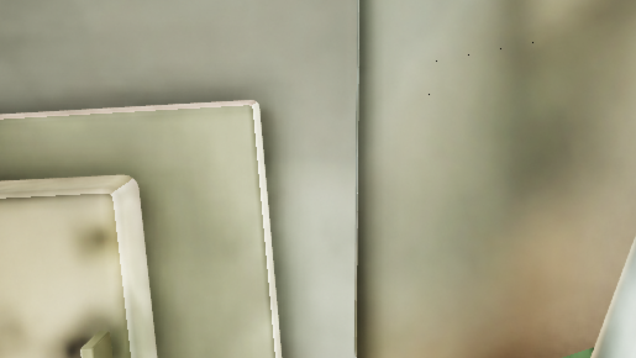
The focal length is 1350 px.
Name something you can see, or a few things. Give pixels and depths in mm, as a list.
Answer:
- cream socket block [125,284]: 166 mm

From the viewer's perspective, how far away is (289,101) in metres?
0.172

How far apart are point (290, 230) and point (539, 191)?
0.032 m

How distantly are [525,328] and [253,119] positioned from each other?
0.044 m

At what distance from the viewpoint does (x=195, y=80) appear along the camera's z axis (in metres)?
0.173

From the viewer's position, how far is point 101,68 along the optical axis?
17.5cm

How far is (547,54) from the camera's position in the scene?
16.5 centimetres

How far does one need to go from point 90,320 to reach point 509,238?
53 millimetres

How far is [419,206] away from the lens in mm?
174

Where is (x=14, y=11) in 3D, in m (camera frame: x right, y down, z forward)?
(-0.039, -0.021, 0.175)

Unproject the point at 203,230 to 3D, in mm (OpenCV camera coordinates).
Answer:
(-15, 7, 173)

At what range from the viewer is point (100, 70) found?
0.574ft

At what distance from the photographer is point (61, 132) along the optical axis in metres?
0.173

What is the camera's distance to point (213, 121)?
0.557ft
